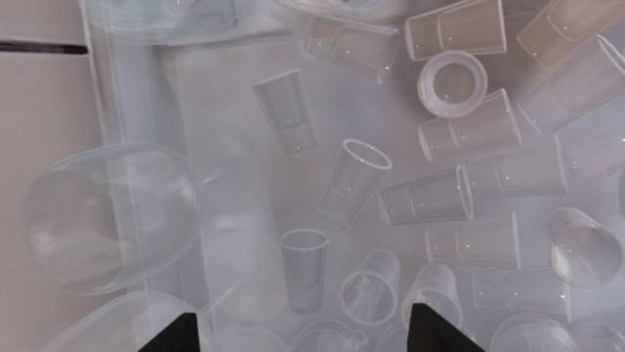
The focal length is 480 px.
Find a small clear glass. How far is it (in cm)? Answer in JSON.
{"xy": [293, 104], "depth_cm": 29.5}
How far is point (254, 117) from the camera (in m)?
0.334
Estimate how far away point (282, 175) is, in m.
0.335
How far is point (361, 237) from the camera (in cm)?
32.7
